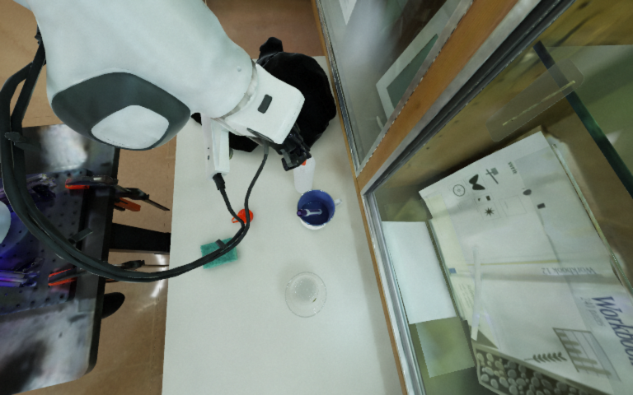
Depth estimate for the white mug at (318, 220), please. Roughly is fine.

approximately 23 inches

How far into the scene is the clear cup at (309, 302), counting from the camera? Roughly is fine.

approximately 20 inches

Is the gap between the camera and pixel (416, 386) smaller than 8.5 inches? Yes or no?

no

Depth to pixel (330, 353), please. Roughly is fine.

approximately 19 inches

How much more distant from the viewpoint is pixel (162, 208) than pixel (380, 322)? Roughly is fine.

approximately 6 inches

How far does the camera sit from pixel (60, 242)? Roughly is fine.

approximately 6 inches

Checking: how far is pixel (251, 123) from my camera right now? Roughly is fine.

approximately 9 inches

